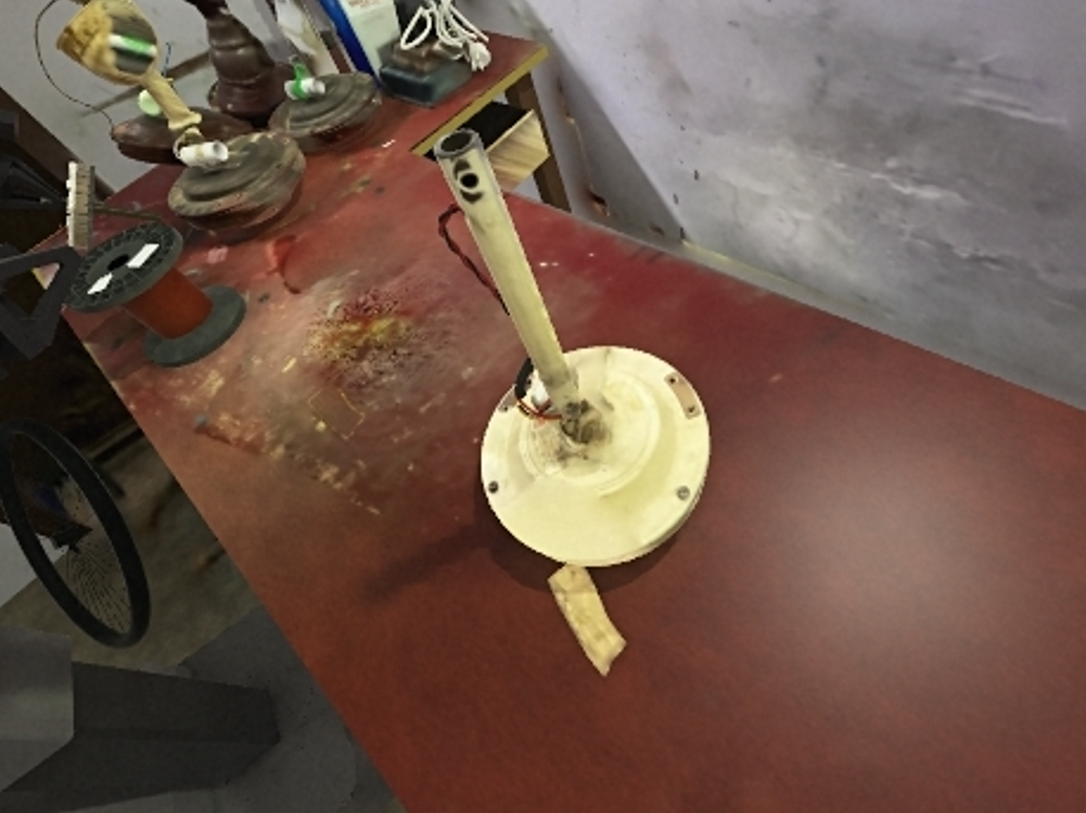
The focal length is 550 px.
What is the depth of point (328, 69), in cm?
119.4
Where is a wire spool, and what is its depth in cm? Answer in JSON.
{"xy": [169, 306], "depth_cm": 71.9}
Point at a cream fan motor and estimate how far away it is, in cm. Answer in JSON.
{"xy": [639, 484], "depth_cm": 45.5}
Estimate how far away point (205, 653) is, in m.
1.28
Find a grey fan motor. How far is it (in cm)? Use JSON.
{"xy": [314, 107], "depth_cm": 100.2}
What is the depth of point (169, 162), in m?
0.97
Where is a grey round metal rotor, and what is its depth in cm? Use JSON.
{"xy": [77, 231], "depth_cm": 85.2}
